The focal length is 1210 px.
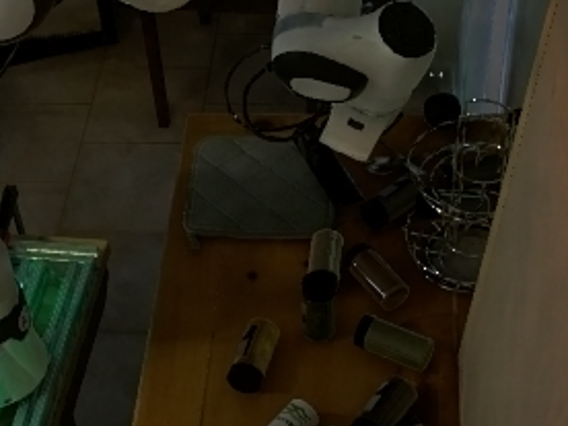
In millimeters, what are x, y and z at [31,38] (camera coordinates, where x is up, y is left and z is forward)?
(501, 720, 3447)

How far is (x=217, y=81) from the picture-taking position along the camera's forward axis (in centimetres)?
336.8

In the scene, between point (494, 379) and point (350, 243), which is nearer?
point (494, 379)

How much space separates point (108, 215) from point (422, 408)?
1658 mm

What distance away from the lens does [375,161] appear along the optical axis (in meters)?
1.792

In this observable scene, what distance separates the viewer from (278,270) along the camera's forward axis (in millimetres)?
1652

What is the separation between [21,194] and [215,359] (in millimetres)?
1656

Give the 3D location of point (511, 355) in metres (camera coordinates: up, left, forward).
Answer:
(-0.134, -0.214, 1.164)

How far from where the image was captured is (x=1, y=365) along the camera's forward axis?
5.129 feet

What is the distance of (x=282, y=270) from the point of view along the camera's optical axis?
165.1 centimetres

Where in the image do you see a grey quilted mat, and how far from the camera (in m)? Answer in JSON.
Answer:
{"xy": [250, 196], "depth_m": 1.747}

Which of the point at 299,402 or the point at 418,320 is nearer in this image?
the point at 299,402

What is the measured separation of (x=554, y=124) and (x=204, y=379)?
62.4 cm

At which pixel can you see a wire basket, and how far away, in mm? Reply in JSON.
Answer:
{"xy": [445, 260], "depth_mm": 1646}

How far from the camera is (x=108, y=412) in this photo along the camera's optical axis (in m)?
2.576

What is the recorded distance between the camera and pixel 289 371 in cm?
152.7

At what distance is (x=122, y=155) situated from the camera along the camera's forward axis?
10.384 ft

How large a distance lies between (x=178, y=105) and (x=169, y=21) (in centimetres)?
39.1

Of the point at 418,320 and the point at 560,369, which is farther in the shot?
the point at 418,320
